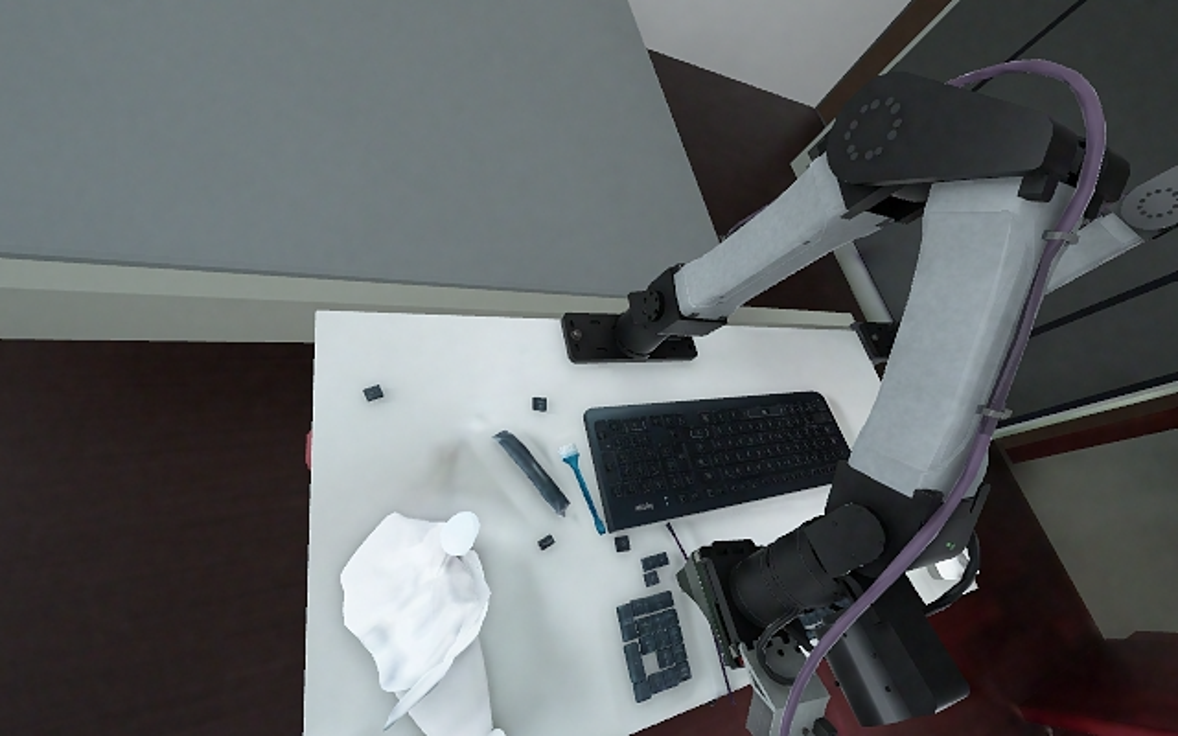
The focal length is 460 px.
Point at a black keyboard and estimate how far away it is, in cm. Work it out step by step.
Position in the image: (740, 464)
Edges: (708, 399), (732, 507)
Size in the image = √((732 - 708)² + (507 - 399)²) = 111 px
Actual size ≈ 14.6 cm
Depth = focal length × actual size / size in the image = 460 × 14.6 / 111 = 60.5 cm
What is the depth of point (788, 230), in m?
0.36
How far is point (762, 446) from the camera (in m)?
0.63
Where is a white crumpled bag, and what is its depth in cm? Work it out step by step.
Position in the image: (391, 608)
Edges: (402, 515), (430, 689)
Size in the image = √((430 - 402)² + (689 - 515)²) = 176 px
Actual size ≈ 14.2 cm
Depth = focal length × actual size / size in the image = 460 × 14.2 / 176 = 37.1 cm
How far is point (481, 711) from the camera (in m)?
0.37
